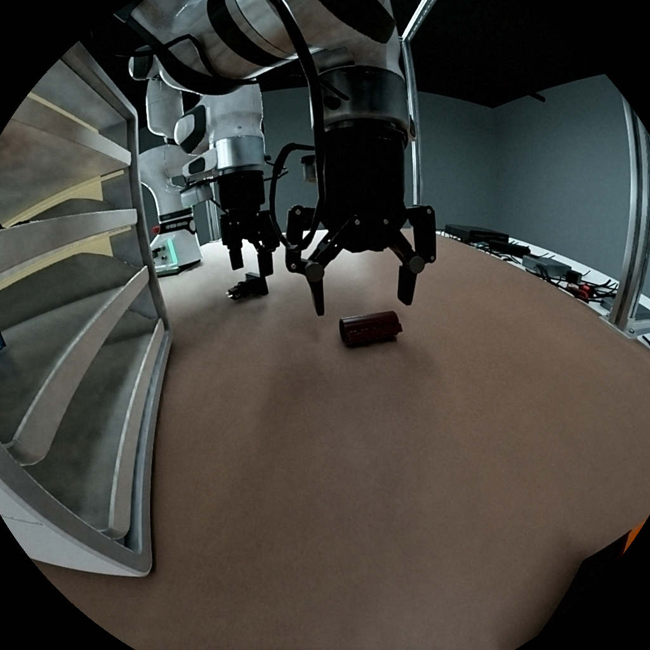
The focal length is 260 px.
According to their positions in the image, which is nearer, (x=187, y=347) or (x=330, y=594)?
(x=330, y=594)

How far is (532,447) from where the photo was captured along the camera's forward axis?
12.9 centimetres

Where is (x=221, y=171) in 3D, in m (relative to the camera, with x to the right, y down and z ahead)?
(-0.157, -0.235, 0.326)

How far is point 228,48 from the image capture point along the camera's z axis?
9.4 cm

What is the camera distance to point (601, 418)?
0.410ft

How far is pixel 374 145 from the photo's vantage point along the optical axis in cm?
16.3

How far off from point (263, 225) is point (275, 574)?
0.37 metres

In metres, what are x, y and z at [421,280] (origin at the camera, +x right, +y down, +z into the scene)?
(0.182, -0.084, 0.464)

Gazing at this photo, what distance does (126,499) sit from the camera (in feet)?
0.29

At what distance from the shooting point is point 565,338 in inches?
9.63

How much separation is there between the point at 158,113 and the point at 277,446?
83.3 cm

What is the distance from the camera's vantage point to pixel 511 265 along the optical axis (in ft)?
1.93

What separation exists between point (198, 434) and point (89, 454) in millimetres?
89

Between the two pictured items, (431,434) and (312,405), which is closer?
(431,434)

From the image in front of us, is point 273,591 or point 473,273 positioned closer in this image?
point 273,591

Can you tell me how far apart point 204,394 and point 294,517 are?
0.14m

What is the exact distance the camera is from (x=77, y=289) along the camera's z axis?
20.4cm
